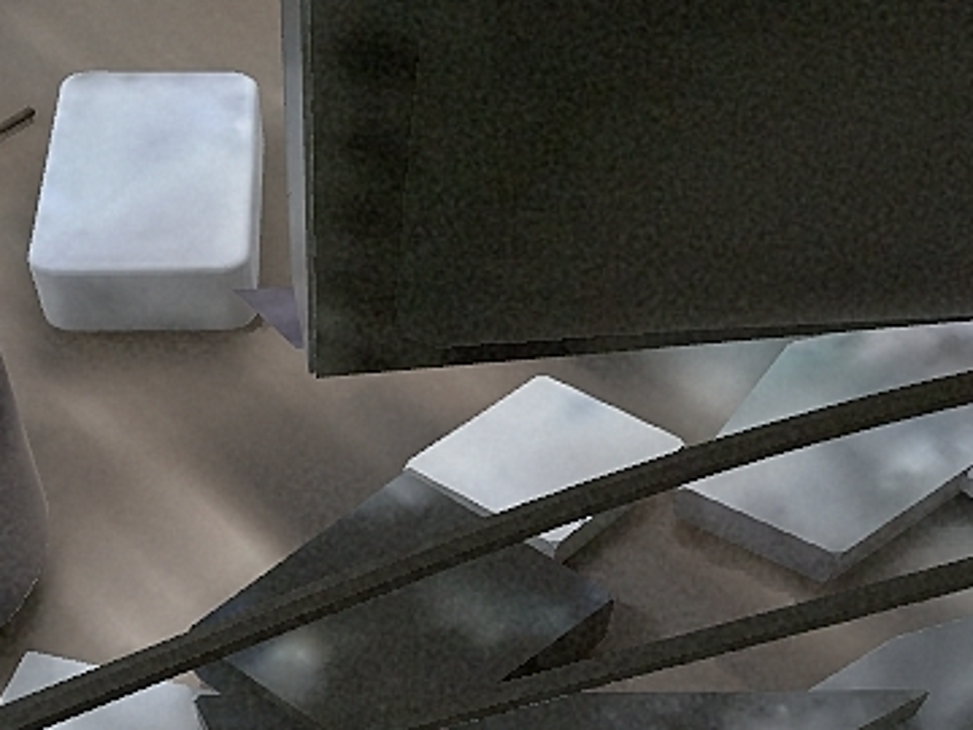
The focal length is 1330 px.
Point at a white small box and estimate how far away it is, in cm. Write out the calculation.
Pixel: (171, 155)
Edges: (37, 202), (262, 202)
Apparent size = 262 - 37 = 225 px
Physical size ≈ 6.8 cm
Depth = focal length * physical size / apparent size = 1330 * 6.8 / 225 = 40.2 cm
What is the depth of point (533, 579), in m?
0.336
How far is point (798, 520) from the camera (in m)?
0.359
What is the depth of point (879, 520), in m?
0.360
